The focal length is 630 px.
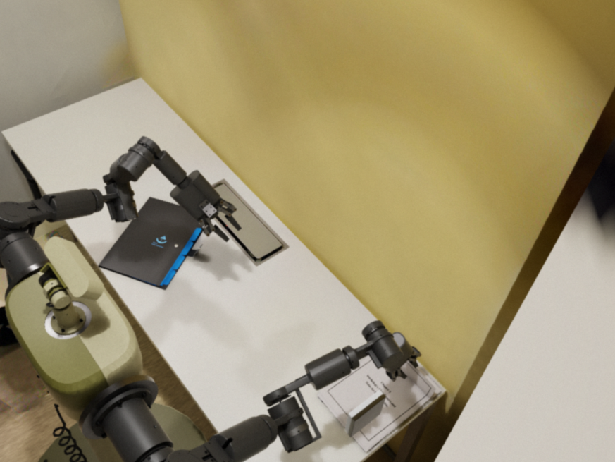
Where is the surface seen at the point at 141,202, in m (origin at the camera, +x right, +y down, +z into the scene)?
(-0.595, -0.103, 2.277)

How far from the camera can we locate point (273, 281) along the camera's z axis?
2.084m

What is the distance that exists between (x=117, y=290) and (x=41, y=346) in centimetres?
76.9

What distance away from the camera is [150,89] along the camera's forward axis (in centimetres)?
268.5

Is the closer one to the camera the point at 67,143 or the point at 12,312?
the point at 12,312

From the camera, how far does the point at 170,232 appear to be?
2176mm

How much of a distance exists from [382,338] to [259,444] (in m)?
0.381

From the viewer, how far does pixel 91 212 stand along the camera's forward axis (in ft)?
5.577

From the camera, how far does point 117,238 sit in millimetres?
2166

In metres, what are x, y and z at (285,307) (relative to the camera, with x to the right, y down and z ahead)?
(-0.070, 0.245, 2.020)

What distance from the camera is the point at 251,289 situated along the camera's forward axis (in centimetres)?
205.8

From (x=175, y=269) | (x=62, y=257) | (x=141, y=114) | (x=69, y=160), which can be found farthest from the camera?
(x=141, y=114)

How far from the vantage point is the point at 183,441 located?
2.099 m

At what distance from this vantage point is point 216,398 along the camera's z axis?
5.953 ft

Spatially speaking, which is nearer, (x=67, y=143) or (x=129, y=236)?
(x=129, y=236)

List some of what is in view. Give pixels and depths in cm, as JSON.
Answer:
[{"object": "dark grey folder", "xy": [152, 261], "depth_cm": 209.4}]

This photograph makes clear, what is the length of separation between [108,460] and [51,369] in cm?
57.8

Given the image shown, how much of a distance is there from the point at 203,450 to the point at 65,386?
292 mm
